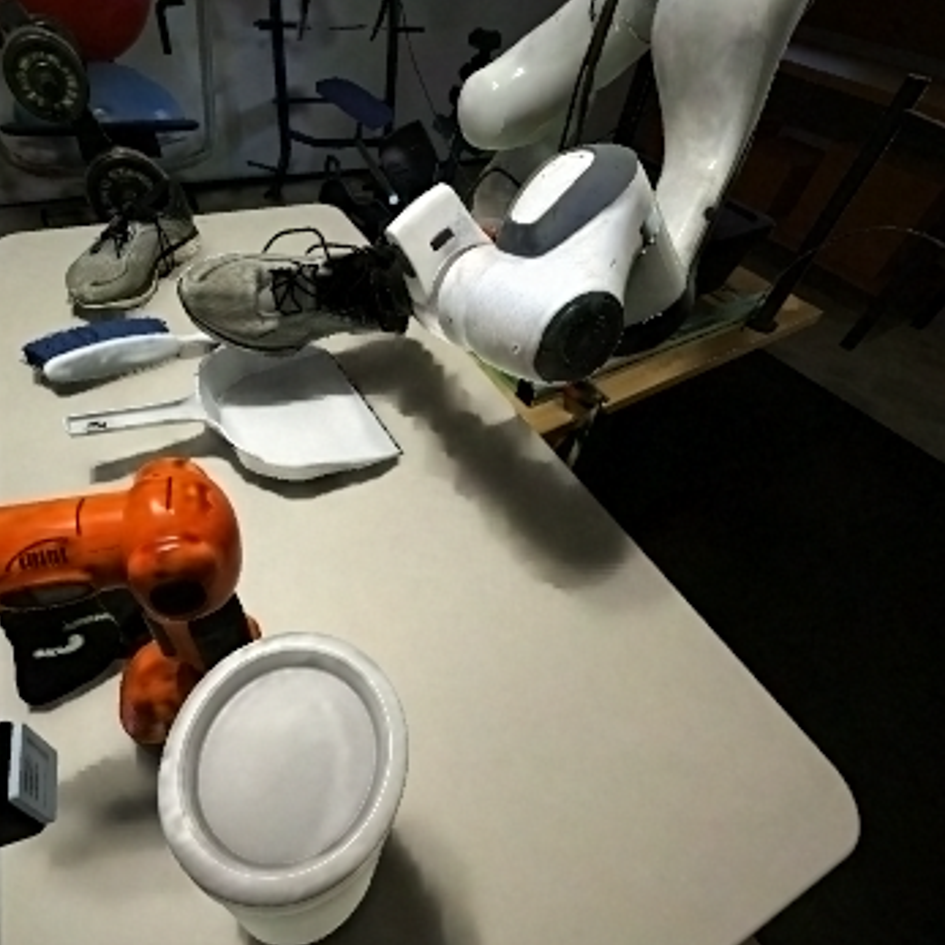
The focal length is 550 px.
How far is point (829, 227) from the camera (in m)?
1.03
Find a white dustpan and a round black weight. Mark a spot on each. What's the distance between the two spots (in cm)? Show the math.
White dustpan: pixel (300, 431), depth: about 66.6 cm
Round black weight: pixel (55, 77), depth: about 96.7 cm
Gap across the image: about 81.0 cm
Depth gap = 96.7 - 66.6 = 30.1 cm
Total distance = sqrt(gap across the image^2 + depth gap^2) = sqrt(81.0^2 + 30.1^2) = 86.4 cm
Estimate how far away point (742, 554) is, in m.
1.72
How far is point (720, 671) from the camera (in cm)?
50.8
